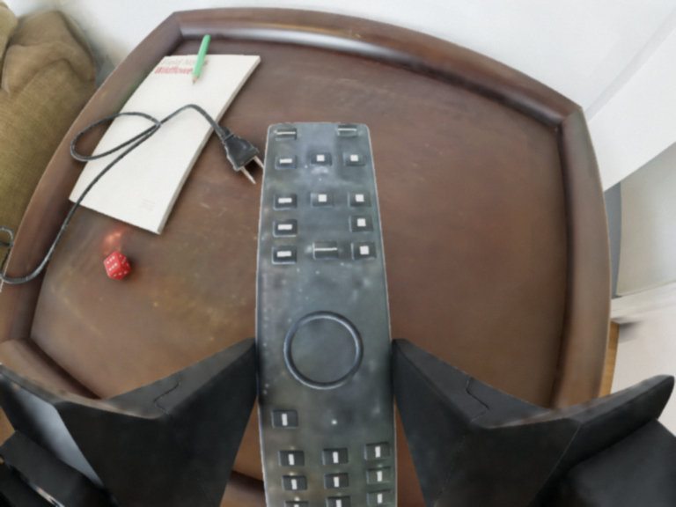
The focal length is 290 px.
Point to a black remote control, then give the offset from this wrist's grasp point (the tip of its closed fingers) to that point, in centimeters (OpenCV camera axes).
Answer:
[317, 400], offset (0.0, 1.0, -1.3)

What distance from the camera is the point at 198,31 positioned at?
24.1 cm

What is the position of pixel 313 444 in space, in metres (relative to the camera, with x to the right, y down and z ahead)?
(-0.007, 0.058, 0.076)

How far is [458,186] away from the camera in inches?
8.03

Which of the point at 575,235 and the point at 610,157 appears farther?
the point at 610,157

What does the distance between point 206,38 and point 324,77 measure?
5.85 inches

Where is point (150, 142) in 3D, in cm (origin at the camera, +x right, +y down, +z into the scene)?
(-15.9, -9.4, 19.9)

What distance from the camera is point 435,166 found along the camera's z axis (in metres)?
0.21

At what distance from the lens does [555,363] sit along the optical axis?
0.17 m

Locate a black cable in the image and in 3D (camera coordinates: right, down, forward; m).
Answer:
[234, 146], at (-0.072, -0.075, 0.186)

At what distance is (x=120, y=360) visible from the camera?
157 mm

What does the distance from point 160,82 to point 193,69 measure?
3.7cm

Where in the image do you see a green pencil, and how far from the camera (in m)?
[197,70], 0.215 m

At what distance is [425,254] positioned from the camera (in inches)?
7.39

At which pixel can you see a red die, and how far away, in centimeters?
[115,260], 16.2 centimeters

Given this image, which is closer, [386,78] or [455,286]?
[455,286]

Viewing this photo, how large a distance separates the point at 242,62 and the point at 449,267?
0.845ft

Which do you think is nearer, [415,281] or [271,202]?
[271,202]

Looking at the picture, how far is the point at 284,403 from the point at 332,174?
7.8cm

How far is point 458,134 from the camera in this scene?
219mm

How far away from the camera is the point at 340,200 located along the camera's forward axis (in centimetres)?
9.8
